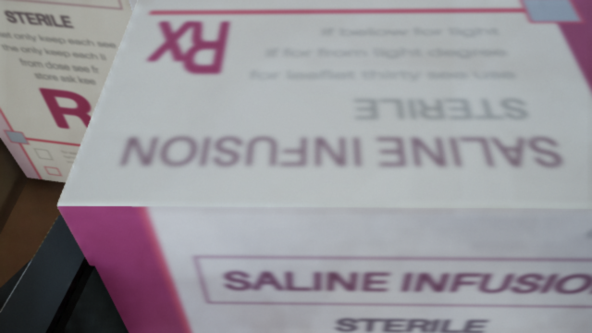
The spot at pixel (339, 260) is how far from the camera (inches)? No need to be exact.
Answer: Maybe 3 inches.
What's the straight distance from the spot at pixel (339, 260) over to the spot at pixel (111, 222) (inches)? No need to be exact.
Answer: About 1 inch, straight-line.
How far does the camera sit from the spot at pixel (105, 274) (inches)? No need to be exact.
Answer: 3 inches.
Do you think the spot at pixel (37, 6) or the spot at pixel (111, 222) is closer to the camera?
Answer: The nearer one is the spot at pixel (111, 222).
